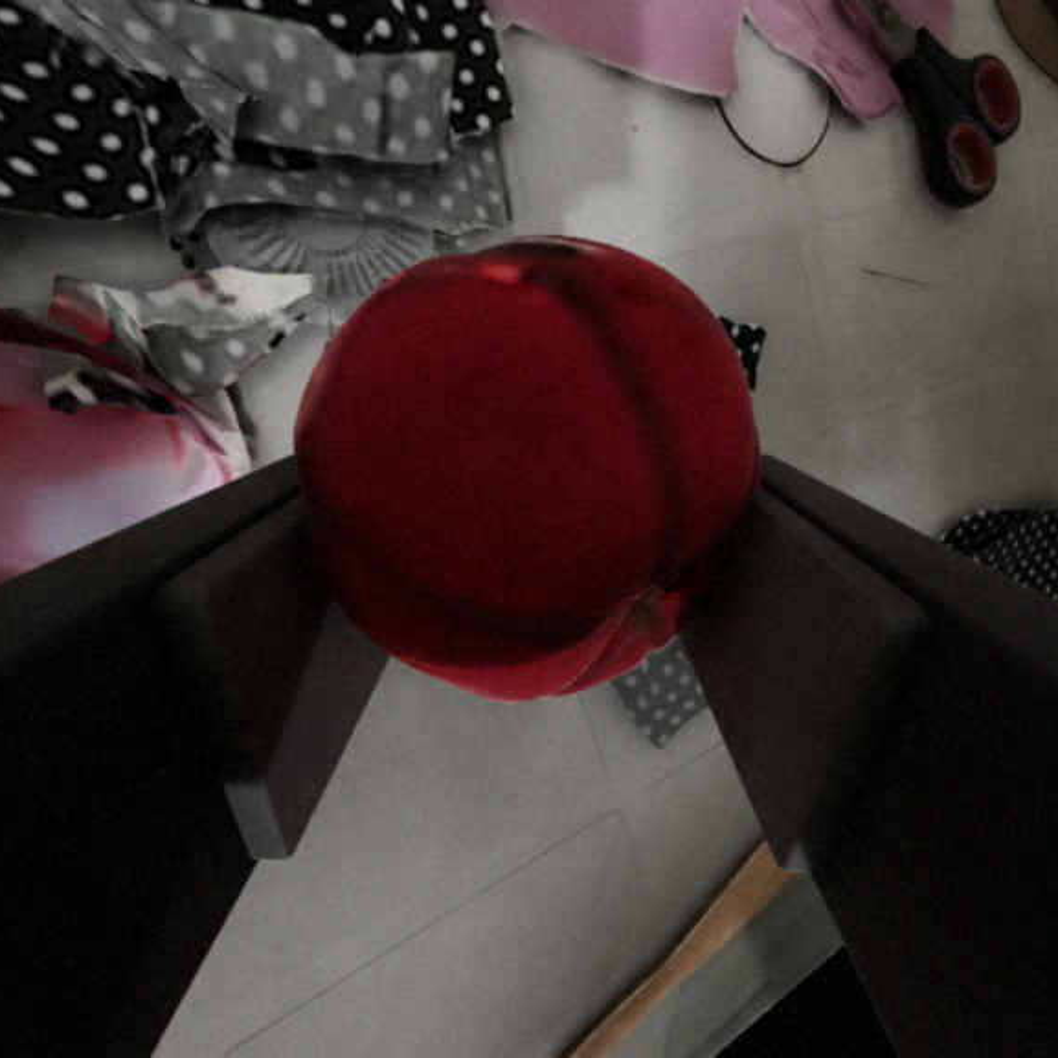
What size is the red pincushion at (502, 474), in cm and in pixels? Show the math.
True span ~ 3.9 cm
Edges: (308, 517), (754, 420)
Span in pixels = sqrt((754 - 308)**2 + (517 - 420)**2) = 456 px
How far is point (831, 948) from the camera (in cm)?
19.9
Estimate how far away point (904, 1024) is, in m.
0.029
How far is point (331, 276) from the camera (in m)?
0.115
